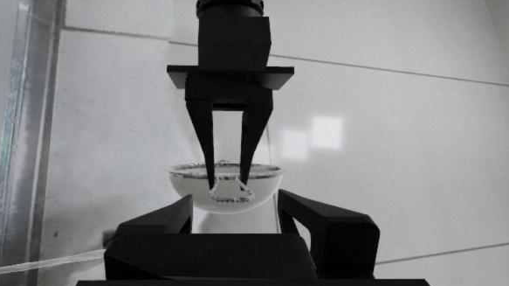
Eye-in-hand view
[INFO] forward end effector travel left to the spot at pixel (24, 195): 10.0 inches.
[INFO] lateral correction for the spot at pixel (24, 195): Left.
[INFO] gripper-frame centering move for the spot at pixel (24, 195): 12.1 inches left, 5.7 inches down.
